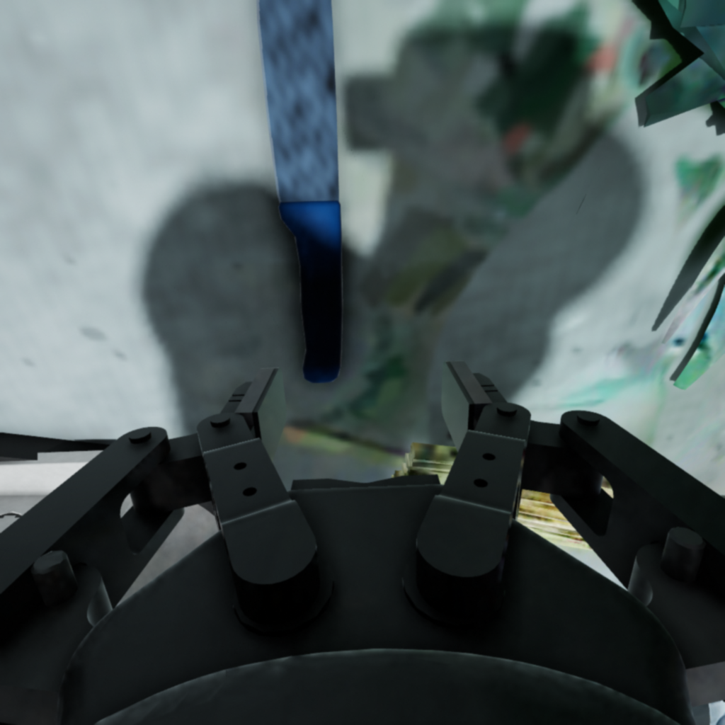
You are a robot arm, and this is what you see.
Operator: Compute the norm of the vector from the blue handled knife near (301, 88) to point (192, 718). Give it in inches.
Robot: 7.6
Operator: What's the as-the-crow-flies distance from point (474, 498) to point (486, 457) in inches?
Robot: 0.6
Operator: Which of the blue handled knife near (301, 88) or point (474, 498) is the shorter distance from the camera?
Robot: point (474, 498)
